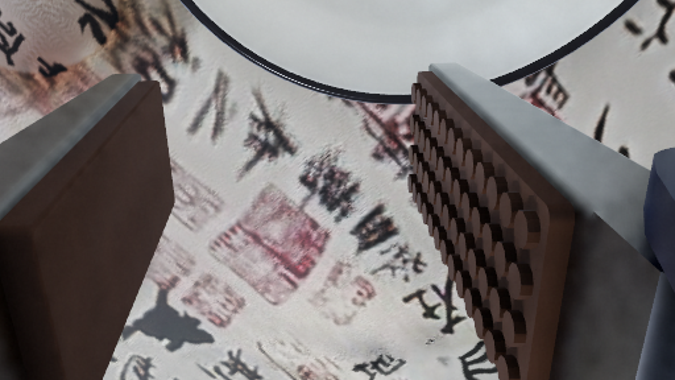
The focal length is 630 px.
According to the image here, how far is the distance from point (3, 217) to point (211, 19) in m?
0.093

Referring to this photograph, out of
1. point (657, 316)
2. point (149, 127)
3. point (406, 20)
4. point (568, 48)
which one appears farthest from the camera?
point (406, 20)

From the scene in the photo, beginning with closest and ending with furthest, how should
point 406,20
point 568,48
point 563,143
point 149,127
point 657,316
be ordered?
point 657,316, point 563,143, point 149,127, point 568,48, point 406,20

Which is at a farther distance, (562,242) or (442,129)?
(442,129)

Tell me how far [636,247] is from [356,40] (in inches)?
4.65

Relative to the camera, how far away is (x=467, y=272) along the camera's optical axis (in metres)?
0.071

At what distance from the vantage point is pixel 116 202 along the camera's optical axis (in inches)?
2.69

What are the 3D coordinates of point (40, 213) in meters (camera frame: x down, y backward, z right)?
(0.002, -0.048, -0.023)

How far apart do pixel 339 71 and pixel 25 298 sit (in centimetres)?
10.0

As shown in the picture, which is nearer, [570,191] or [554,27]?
[570,191]

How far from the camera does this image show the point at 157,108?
0.092 meters

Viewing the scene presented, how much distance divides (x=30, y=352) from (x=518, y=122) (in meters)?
0.051

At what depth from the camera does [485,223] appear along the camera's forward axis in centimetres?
6.1

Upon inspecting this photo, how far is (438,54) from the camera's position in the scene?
0.144 m

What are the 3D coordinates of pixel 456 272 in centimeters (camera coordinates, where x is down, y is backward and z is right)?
(1.0, -7.4, 1.4)

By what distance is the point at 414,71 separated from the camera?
139 mm

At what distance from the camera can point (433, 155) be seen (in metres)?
0.083

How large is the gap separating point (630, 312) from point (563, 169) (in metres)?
0.016

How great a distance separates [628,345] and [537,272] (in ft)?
0.036

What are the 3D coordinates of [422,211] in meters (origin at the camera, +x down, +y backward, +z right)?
(0.003, -0.091, 0.012)

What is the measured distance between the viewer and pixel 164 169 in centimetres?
9.4

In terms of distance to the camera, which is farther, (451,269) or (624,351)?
(451,269)

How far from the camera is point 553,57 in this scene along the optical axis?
12.7 centimetres
